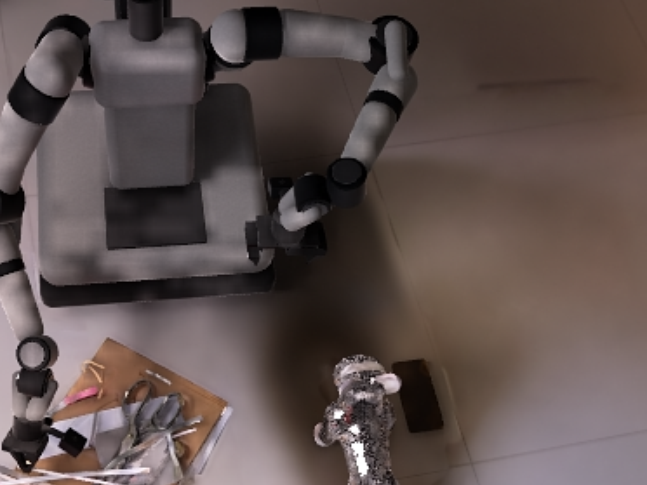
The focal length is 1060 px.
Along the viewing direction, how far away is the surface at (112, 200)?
approximately 2.14 m
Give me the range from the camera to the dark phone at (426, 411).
approximately 2.17 m
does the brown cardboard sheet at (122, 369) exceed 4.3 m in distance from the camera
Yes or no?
no
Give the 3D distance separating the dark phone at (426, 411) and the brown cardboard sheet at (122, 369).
approximately 0.63 m
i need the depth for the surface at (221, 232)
approximately 2.14 m
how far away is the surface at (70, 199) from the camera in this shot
approximately 2.14 m
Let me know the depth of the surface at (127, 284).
approximately 2.15 m
